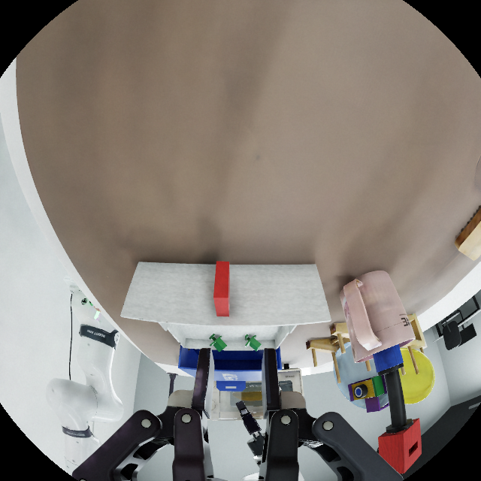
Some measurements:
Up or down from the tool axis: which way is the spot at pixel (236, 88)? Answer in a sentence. In the gripper's own frame, the vertical direction toward the spot at pixel (236, 88) is up.
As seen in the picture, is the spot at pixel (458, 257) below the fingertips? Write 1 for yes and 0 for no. 0.
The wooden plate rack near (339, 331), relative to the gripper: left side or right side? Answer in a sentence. The lateral correction needed for the wooden plate rack near (339, 331) is to the right.
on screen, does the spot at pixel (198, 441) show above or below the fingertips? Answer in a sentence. The spot at pixel (198, 441) appears below the fingertips in the image.
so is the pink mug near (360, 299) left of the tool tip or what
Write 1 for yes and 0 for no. 0
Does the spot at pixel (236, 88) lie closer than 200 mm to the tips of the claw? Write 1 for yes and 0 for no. 1
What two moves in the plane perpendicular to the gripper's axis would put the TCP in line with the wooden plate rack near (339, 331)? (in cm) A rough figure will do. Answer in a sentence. The in-plane displacement from the gripper axis to the wooden plate rack near (339, 331) amounts to 19 cm to the right and 18 cm down.
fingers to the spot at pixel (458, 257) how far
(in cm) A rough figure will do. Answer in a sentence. The separation between the fingertips and the spot at pixel (458, 257) measures 41 cm.
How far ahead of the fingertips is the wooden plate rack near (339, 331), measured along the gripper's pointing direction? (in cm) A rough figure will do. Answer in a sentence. The approach depth from the fingertips to the wooden plate rack near (339, 331) is about 15 cm.
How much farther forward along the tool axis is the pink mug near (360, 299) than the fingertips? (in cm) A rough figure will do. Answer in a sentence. The pink mug near (360, 299) lies ahead of the gripper tips, along the gripper axis, by 7 cm.
